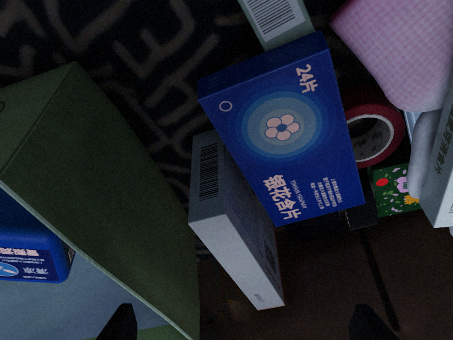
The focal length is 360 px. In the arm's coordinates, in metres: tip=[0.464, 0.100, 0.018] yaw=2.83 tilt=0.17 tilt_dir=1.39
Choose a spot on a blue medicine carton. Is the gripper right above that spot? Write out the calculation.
Blue medicine carton: at (270, 143)
Going straight down, the gripper lands at: (233, 142)
Gap right in the picture ≈ 0.017 m
Gap up in the picture ≈ -0.001 m
Picture right, in the arm's axes = (cos(yaw), sin(yaw)) = (cos(2.83), sin(2.83)) = (-0.952, 0.307)
Picture up, in the arm's axes = (-sin(yaw), cos(yaw)) = (-0.307, -0.952)
Move = gap right × picture right + gap up × picture up = 0.017 × (-0.952, 0.307) + (-0.001) × (-0.307, -0.952) = (-0.016, 0.006) m
Goal = tip + move = (0.464, 0.100) + (-0.016, 0.006) = (0.448, 0.106) m
Distance to move = √((-0.016)² + 0.006²) = 0.017 m
Lined up (within 0.02 m)? 0.017 < 0.02, so yes
